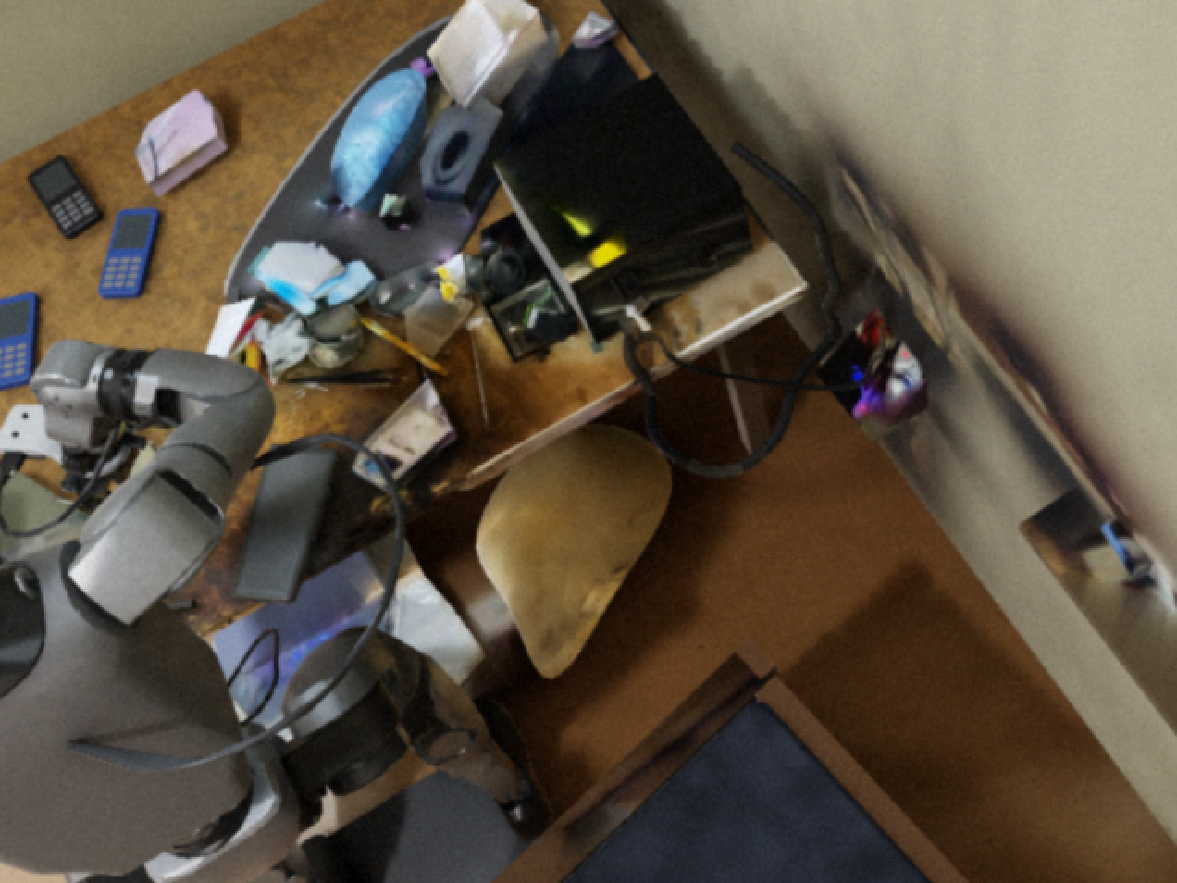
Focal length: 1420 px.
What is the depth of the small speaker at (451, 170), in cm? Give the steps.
Physical size ≈ 13.8 cm
Opposite edges: (432, 211), (486, 102)
Size in the image = √((486 − 432)² + (211 − 102)²) = 122 px
Distance from the camera = focal length × physical size / size in the image = 1420 × 13.8 / 122 = 160.6 cm
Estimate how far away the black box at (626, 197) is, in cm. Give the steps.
Physical size ≈ 21.3 cm
Opposite edges: (576, 116), (685, 292)
Size in the image = √((685 − 576)² + (292 − 116)²) = 207 px
Distance from the camera = focal length × physical size / size in the image = 1420 × 21.3 / 207 = 146.1 cm
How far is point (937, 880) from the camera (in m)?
1.407
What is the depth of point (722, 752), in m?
1.481
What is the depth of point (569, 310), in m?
1.497
